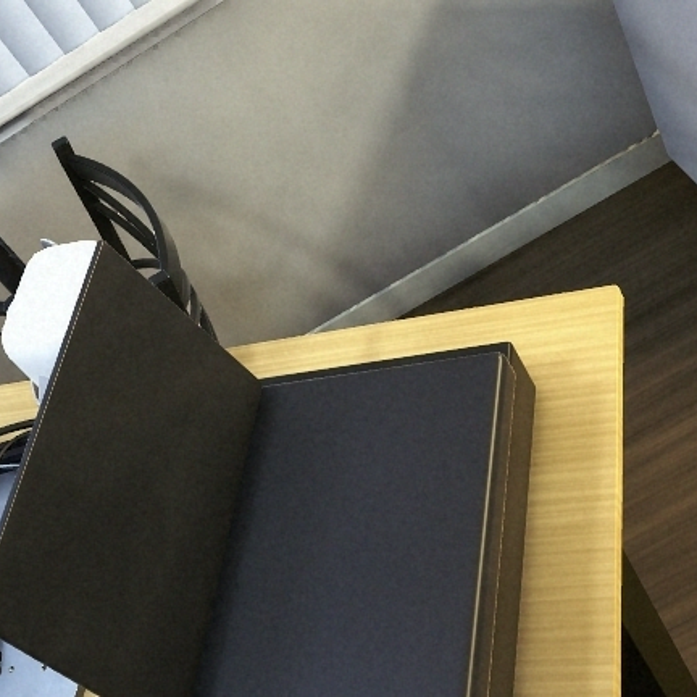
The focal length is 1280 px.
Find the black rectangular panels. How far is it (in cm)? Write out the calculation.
Pixel: (150, 460)
Edges: (26, 447), (498, 580)
Size in pixels = √((498 - 26)² + (580 - 447)²) = 490 px
Real size ≈ 37.0 cm
Distance = focal length · real size / size in pixels = 1280 · 37.0 / 490 = 96.7 cm
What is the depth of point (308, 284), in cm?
260.0
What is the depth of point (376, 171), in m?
2.459
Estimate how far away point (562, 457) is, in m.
1.141
